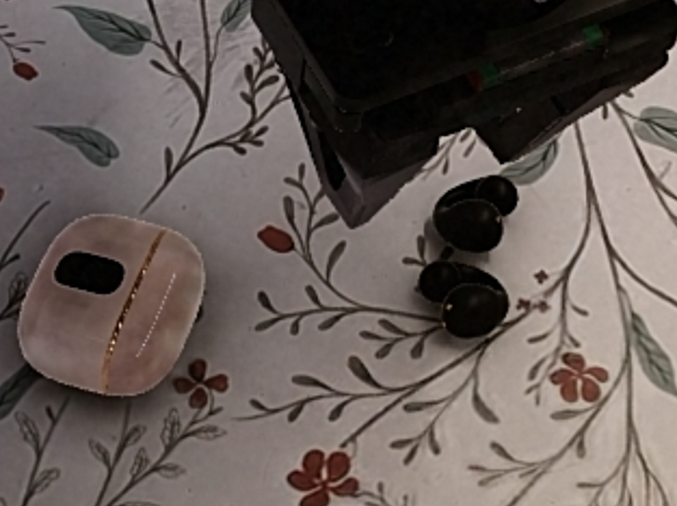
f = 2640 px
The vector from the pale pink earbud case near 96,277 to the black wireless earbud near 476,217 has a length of 109 millimeters.
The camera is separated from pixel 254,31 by 811 millimeters.
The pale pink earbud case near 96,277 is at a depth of 724 millimeters.
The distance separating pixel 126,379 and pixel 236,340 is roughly 41 millimeters.
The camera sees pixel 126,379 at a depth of 713 millimeters.
